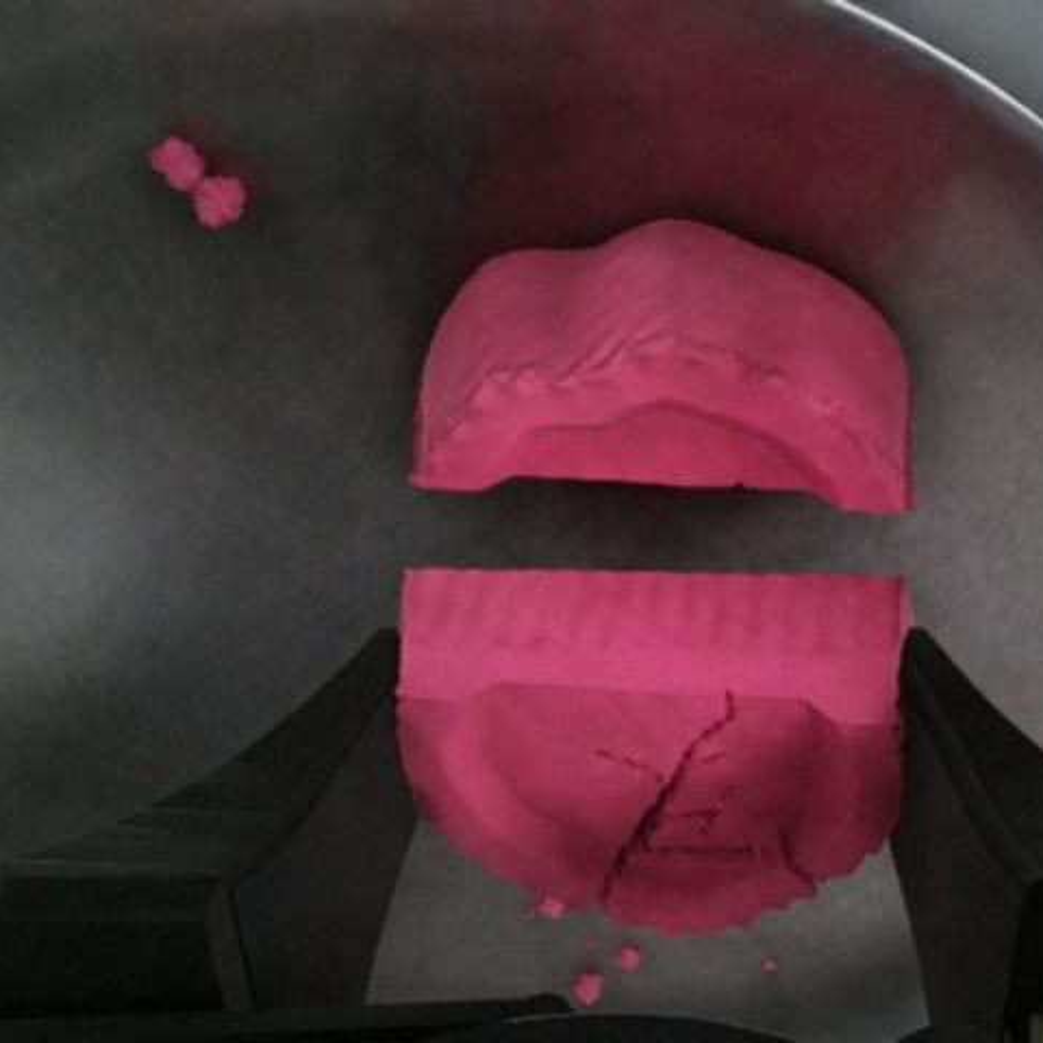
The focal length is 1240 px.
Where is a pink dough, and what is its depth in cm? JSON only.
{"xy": [700, 366], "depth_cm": 14.1}
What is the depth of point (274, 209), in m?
0.16
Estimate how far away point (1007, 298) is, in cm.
16.3
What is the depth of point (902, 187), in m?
0.15
